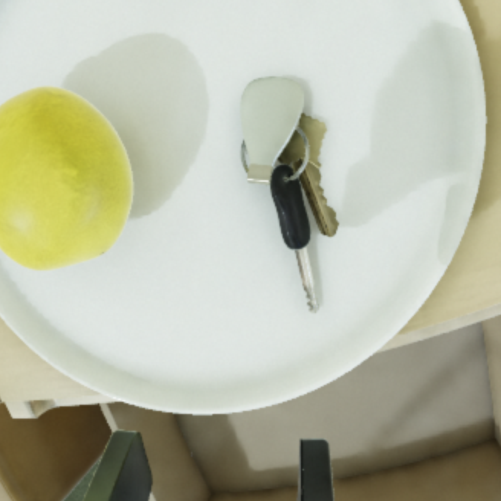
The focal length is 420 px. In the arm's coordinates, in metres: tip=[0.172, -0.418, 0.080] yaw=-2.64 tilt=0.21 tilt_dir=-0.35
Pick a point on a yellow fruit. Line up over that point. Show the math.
Yellow fruit: at (40, 213)
Where the gripper would land: (270, 340)
Error right in the image ≈ -0.068 m
Error up in the image ≈ 0.060 m
Image right, in the arm's axes = (cos(yaw), sin(yaw)) = (cos(-2.64), sin(-2.64)) = (-0.877, -0.481)
Image up, in the arm's axes = (-sin(yaw), cos(yaw)) = (0.481, -0.877)
Move = error right × image right + error up × image up = -0.068 × (-0.877, -0.481) + 0.060 × (0.481, -0.877) = (0.088, -0.020) m
New position = tip + move = (0.172, -0.418) + (0.088, -0.020) = (0.260, -0.438) m
Distance to move = √(0.088² + (-0.020)²) = 0.090 m
Already lined up (within 0.02 m)? 0.090 ≥ 0.02, so no
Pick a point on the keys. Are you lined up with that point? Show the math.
Keys: at (260, 109)
Where the gripper would land: (270, 340)
Error right in the image ≈ -0.003 m
Error up in the image ≈ 0.096 m
Image right, in the arm's axes = (cos(yaw), sin(yaw)) = (cos(-2.64), sin(-2.64)) = (-0.877, -0.481)
Image up, in the arm's axes = (-sin(yaw), cos(yaw)) = (0.481, -0.877)
Move = error right × image right + error up × image up = -0.003 × (-0.877, -0.481) + 0.096 × (0.481, -0.877) = (0.049, -0.083) m
New position = tip + move = (0.172, -0.418) + (0.049, -0.083) = (0.221, -0.501) m
Distance to move = √(0.049² + (-0.083)²) = 0.096 m
Lined up (within 0.02 m)? 0.096 ≥ 0.02, so no
